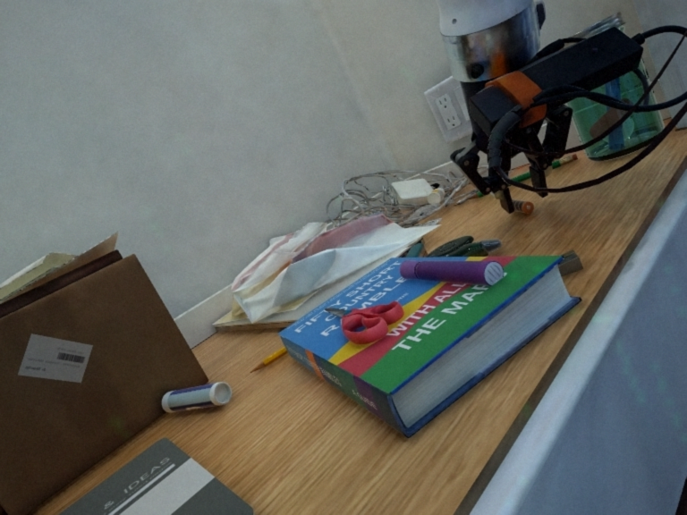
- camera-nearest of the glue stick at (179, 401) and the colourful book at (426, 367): The colourful book.
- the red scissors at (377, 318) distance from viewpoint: 34.7 cm.
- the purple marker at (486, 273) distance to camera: 32.4 cm.
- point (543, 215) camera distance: 54.0 cm.
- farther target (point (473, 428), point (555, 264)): Point (555, 264).
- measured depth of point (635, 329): 30.7 cm.
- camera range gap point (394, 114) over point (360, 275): 43.3 cm.
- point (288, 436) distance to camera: 33.8 cm.
